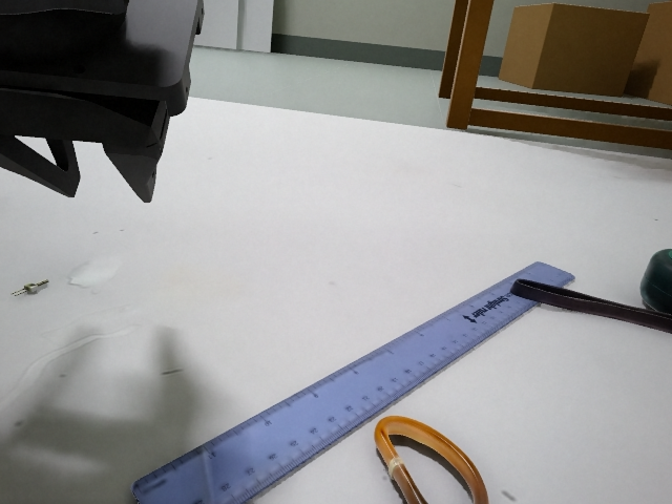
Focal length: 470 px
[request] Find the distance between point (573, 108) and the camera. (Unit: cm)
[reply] About 131.4 centimeters
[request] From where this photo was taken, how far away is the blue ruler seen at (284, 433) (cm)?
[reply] About 18.8 centimeters
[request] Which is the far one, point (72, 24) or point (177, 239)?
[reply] Point (177, 239)
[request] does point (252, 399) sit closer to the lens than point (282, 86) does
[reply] Yes
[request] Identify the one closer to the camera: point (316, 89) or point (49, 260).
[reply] Point (49, 260)
